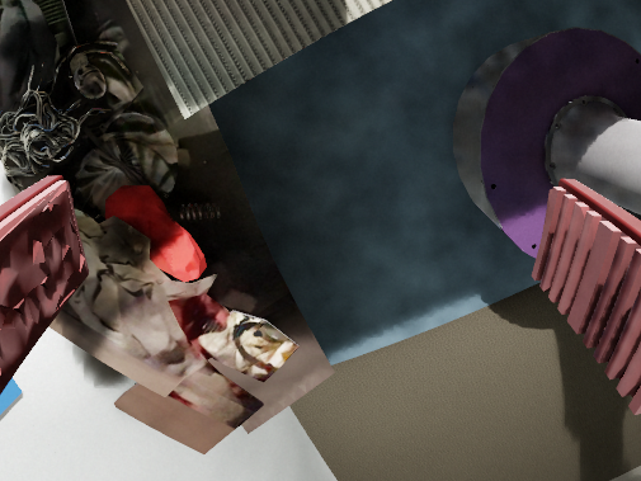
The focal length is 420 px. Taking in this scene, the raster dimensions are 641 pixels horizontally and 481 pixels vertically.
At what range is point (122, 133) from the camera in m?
0.69

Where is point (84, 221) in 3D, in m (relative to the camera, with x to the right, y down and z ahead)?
(-0.368, -0.028, 0.585)

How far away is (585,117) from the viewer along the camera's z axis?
2.388 feet

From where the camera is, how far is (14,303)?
0.05 m

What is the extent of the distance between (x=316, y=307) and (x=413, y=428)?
63.5cm

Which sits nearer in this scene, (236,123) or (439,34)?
(439,34)

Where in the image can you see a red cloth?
(180, 249)

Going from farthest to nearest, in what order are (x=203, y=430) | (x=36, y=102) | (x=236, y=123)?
(x=236, y=123), (x=203, y=430), (x=36, y=102)

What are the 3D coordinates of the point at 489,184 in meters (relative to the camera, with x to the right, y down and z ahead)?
(0.361, -0.118, 0.844)

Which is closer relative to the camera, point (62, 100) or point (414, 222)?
point (62, 100)

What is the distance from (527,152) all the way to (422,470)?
4.439 ft

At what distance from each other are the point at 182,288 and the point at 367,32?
2.701ft

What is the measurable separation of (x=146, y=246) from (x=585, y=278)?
23.28 inches

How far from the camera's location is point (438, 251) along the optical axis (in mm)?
1224

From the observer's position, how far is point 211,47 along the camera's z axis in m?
0.40

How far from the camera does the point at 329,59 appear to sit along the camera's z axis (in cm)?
107.0

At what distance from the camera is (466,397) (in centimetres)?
139.8

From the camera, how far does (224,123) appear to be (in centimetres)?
115.2
